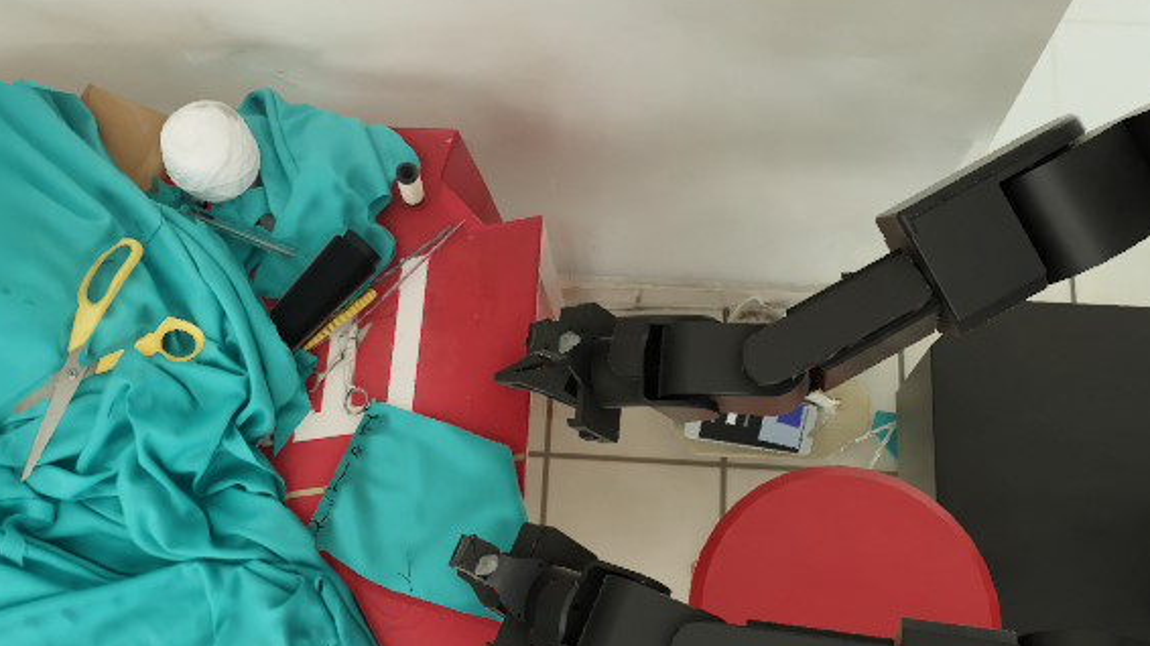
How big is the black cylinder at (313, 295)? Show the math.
Actual size ~ 10.8 cm
Endpoints: (276, 333), (367, 241)
Apparent size = sqrt((367 - 276)**2 + (333 - 241)**2) = 129 px
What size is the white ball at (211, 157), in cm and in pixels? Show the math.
Actual size ~ 9.1 cm
Endpoints: (185, 105), (232, 198)
Apparent size = sqrt((232 - 185)**2 + (198 - 105)**2) = 104 px
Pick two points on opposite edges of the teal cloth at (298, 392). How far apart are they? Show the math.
Actual size ~ 7.6 cm
Endpoints: (288, 438), (308, 351)
Apparent size = sqrt((308 - 288)**2 + (438 - 351)**2) = 89 px
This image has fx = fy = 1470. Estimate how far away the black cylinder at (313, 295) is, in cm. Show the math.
Distance = focal length * actual size / apparent size = 1470 * 10.8 / 129 = 123.1 cm
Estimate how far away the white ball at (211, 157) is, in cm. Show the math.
Distance = focal length * actual size / apparent size = 1470 * 9.1 / 104 = 128.6 cm
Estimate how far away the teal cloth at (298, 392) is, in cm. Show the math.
Distance = focal length * actual size / apparent size = 1470 * 7.6 / 89 = 125.5 cm
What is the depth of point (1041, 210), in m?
1.094
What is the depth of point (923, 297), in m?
1.088
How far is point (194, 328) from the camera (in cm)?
121.5
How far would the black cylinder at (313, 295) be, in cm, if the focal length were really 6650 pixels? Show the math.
Distance = focal length * actual size / apparent size = 6650 * 10.8 / 129 = 556.7 cm
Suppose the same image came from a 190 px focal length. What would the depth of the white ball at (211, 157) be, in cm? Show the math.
Distance = focal length * actual size / apparent size = 190 * 9.1 / 104 = 16.6 cm
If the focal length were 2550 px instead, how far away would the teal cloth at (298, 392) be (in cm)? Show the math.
Distance = focal length * actual size / apparent size = 2550 * 7.6 / 89 = 217.8 cm
